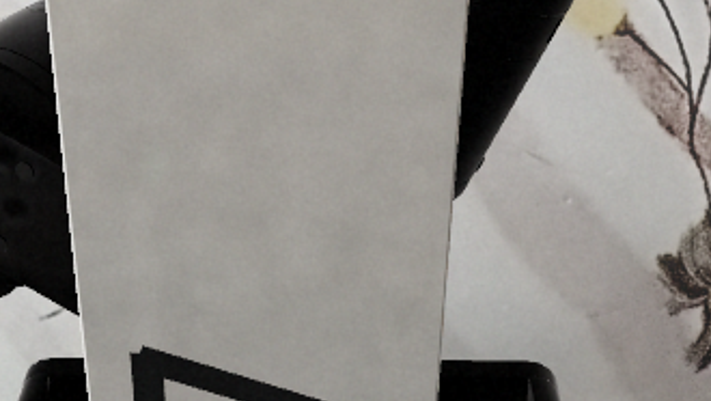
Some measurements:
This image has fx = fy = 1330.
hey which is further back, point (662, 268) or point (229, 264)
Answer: I'd go with point (662, 268).
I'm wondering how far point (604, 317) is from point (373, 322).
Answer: About 0.748 m.
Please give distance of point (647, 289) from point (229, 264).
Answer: The distance is about 0.762 m.
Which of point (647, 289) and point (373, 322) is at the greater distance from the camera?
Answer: Point (647, 289) is further away.
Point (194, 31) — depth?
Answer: It's roughly 0.108 m from the lens.
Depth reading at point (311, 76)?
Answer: I'd say 0.110 m.
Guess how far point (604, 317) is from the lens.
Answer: The depth is 0.852 m.
